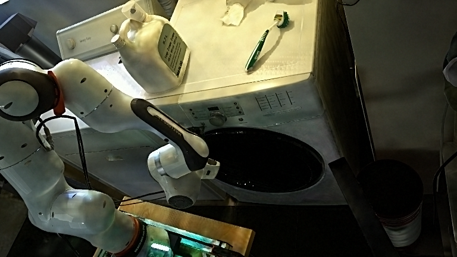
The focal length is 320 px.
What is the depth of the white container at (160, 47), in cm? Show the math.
Actual size ~ 27.6 cm
Edges: (128, 19), (178, 86)
Apparent size = sqrt((178 - 128)**2 + (86 - 19)**2) = 84 px
Distance from the camera = focal length * actual size / apparent size = 320 * 27.6 / 84 = 105.1 cm
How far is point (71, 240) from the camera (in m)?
2.437
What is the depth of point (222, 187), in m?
1.692
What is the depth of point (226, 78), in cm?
106.3
